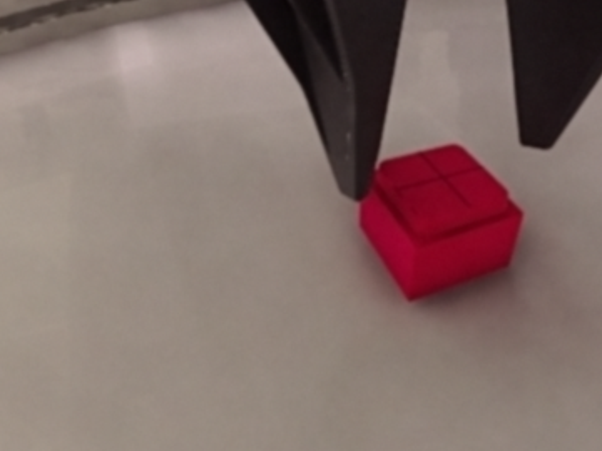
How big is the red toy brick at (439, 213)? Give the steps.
Actual size ~ 3.7 cm
Edge pixels: (417, 152), (464, 281)
Apparent size = sqrt((464 - 417)**2 + (281 - 152)**2) = 137 px
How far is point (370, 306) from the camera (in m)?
0.129
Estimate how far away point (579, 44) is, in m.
0.114
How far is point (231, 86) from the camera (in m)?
0.229
